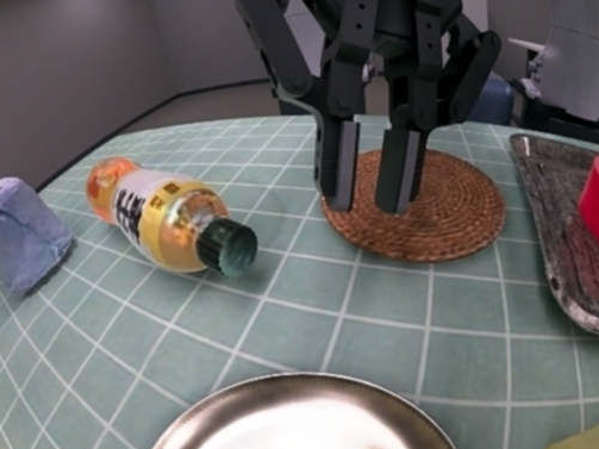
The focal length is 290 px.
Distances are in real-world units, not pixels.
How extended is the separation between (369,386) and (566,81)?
53.9 cm

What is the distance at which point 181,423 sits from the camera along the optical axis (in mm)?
101

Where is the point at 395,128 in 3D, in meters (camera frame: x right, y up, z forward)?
(0.044, 0.043, 0.120)

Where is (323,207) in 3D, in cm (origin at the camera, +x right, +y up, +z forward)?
(1.8, 1.3, 22.0)

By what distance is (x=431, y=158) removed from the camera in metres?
0.254

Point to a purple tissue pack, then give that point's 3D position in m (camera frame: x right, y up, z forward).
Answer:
(5,245), at (-0.278, -0.023, 0.169)

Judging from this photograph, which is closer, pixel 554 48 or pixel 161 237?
pixel 161 237

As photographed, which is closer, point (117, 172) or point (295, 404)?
point (295, 404)

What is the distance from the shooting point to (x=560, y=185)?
0.647ft

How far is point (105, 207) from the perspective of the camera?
0.670 ft

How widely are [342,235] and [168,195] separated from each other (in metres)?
0.115

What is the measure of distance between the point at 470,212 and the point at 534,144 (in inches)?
6.54

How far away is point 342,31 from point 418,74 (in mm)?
36

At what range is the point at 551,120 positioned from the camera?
0.322 m

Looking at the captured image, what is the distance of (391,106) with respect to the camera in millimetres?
124

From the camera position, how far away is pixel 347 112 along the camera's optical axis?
102mm

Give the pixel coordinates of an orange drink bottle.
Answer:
(166, 205)

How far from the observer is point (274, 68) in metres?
0.093

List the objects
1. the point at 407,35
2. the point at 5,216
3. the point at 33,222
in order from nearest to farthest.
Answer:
the point at 407,35 < the point at 5,216 < the point at 33,222
